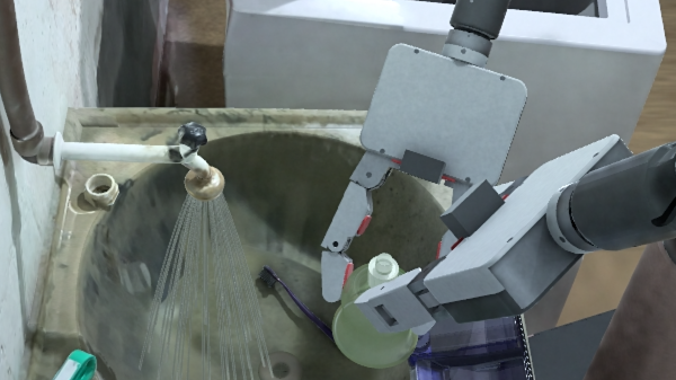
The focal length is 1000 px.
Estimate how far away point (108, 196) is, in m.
1.299
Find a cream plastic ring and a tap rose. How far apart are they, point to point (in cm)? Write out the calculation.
Cream plastic ring: pixel (113, 192), depth ≈ 130.3 cm
Tap rose: pixel (197, 193), depth ≈ 111.2 cm
Offset across the image ≈ 13.6 cm
Depth offset = 130.3 − 111.2 = 19.1 cm
Distance = √(offset across the image² + depth offset²) = √(13.6² + 19.1²) = 23.4 cm
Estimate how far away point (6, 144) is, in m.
1.058
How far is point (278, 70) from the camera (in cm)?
160.3
